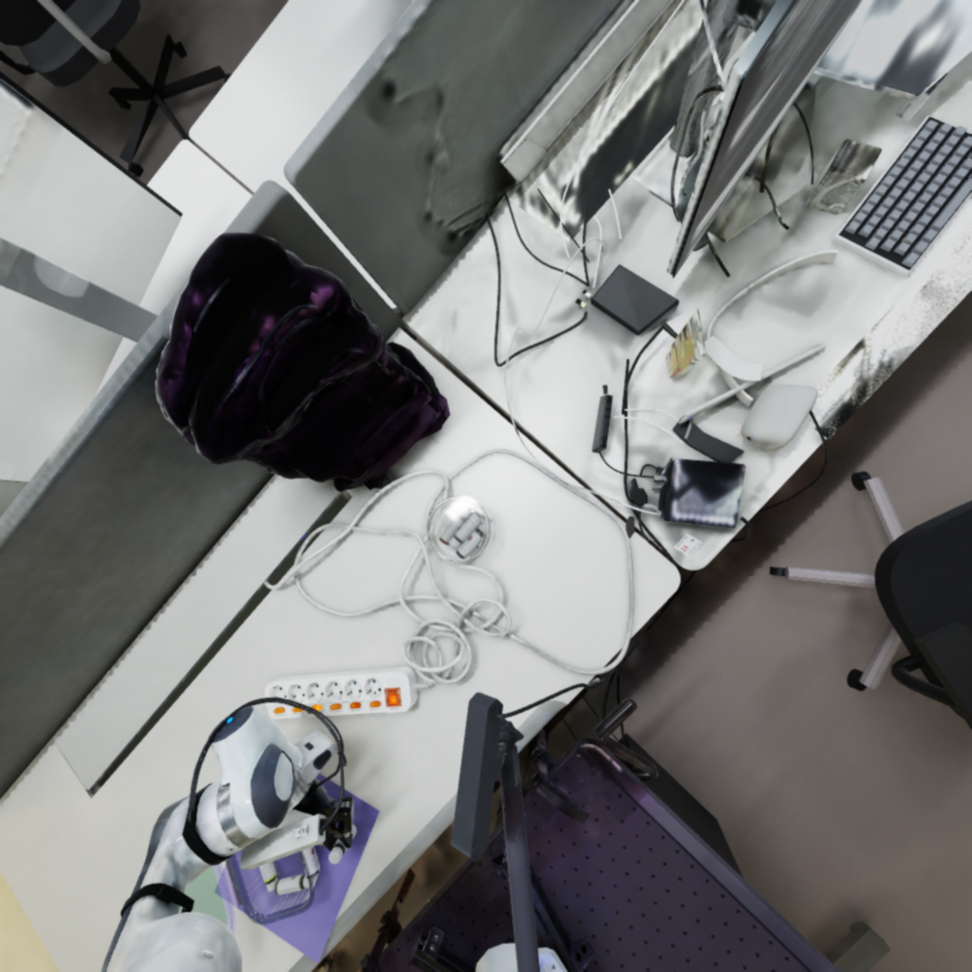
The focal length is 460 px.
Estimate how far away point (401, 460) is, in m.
0.962
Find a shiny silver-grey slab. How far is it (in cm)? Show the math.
Position in the image: (863, 157)
Edges: (826, 165), (859, 187)
Size in pixels = √((859 - 826)² + (187 - 165)²) = 40 px
Physical size ≈ 7.1 cm
Distance from the camera = focal length · physical size / size in pixels = 460 · 7.1 / 40 = 81.7 cm
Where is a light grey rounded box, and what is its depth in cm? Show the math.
Position in the image: (775, 423)
Edges: (756, 400), (800, 427)
Size in pixels = √((800 - 756)² + (427 - 400)²) = 52 px
Physical size ≈ 8.7 cm
Distance from the camera = focal length · physical size / size in pixels = 460 · 8.7 / 52 = 77.0 cm
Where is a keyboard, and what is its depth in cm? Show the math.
Position in the image: (945, 161)
Edges: (882, 171), (949, 223)
Size in pixels = √((949 - 882)² + (223 - 171)²) = 85 px
Physical size ≈ 14.1 cm
Distance from the camera = focal length · physical size / size in pixels = 460 · 14.1 / 85 = 76.3 cm
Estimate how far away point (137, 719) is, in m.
1.039
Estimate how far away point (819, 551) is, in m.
1.422
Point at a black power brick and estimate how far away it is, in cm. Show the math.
Position in the image: (645, 310)
Edges: (604, 282), (662, 320)
Size in pixels = √((662 - 604)² + (320 - 282)²) = 69 px
Physical size ≈ 13.1 cm
Distance from the camera = focal length · physical size / size in pixels = 460 · 13.1 / 69 = 87.3 cm
